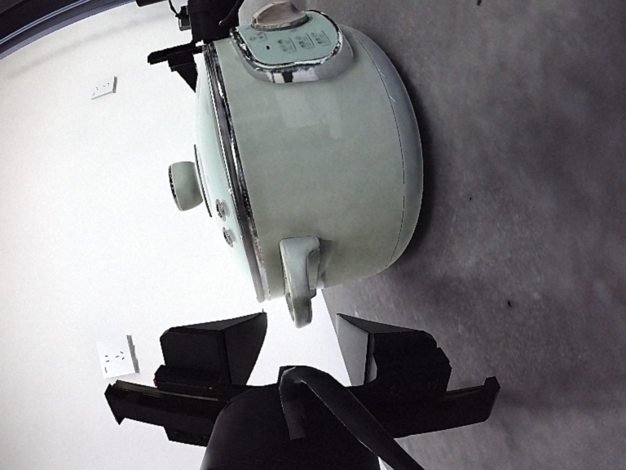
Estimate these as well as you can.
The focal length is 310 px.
In terms of distance to the camera, which is greater: the clear glass lid at pixel (196, 184) or pixel (292, 113)? Answer: The clear glass lid at pixel (196, 184).
distance camera the green pot at pixel (359, 150) Answer: 17.3 cm.
Depth-wise, pixel (99, 55) or pixel (57, 281): which comes first? Answer: Pixel (57, 281).
